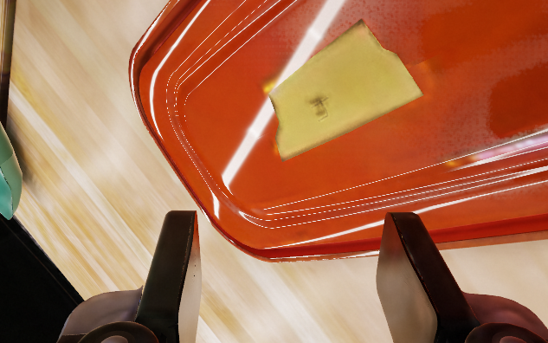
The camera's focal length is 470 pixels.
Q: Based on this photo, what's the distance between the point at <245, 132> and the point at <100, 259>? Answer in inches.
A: 13in
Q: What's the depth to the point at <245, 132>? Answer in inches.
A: 7in
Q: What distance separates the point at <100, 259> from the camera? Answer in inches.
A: 17in
